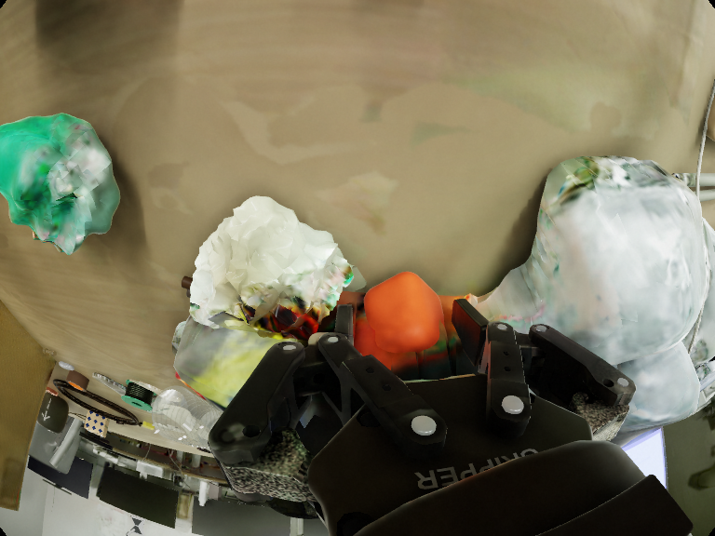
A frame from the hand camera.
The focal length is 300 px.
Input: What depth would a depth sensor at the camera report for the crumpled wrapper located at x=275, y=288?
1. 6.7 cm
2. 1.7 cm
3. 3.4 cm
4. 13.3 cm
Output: 4.
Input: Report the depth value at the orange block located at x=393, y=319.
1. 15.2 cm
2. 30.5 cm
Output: 1.
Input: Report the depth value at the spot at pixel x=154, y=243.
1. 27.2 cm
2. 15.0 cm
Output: 2.
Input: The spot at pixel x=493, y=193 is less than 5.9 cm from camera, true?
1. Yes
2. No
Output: 2.
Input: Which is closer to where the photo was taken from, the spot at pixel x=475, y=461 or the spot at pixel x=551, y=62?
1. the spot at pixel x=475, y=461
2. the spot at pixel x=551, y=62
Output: 1.
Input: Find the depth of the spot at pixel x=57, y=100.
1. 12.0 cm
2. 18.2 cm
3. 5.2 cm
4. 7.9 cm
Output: 4.
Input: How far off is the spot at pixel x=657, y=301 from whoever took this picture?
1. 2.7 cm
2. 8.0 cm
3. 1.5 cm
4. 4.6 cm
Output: 2.
